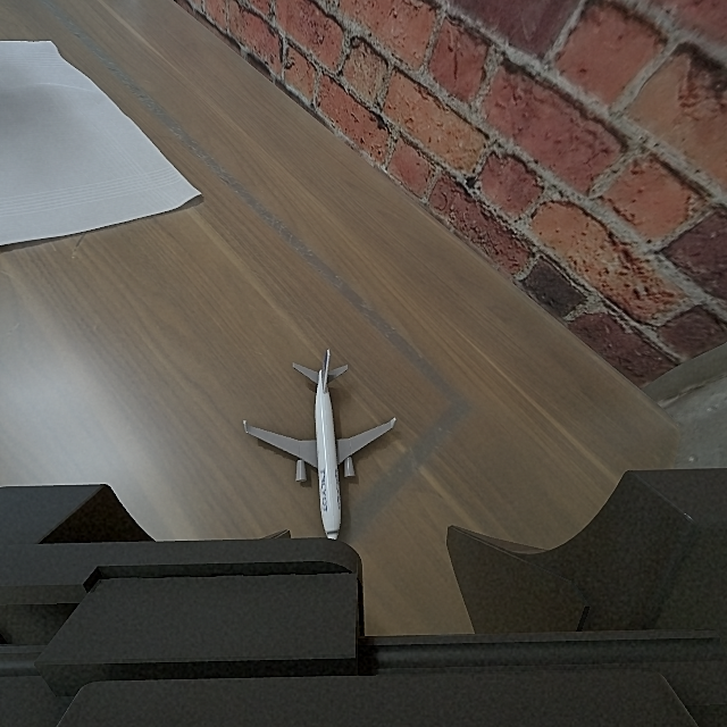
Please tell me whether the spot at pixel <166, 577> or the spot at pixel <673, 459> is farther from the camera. the spot at pixel <673, 459>
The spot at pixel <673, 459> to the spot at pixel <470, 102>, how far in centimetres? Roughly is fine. 53 cm
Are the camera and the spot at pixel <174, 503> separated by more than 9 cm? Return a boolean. true
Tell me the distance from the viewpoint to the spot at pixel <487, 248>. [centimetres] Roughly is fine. 50 cm
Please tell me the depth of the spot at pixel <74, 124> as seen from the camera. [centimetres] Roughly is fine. 40 cm
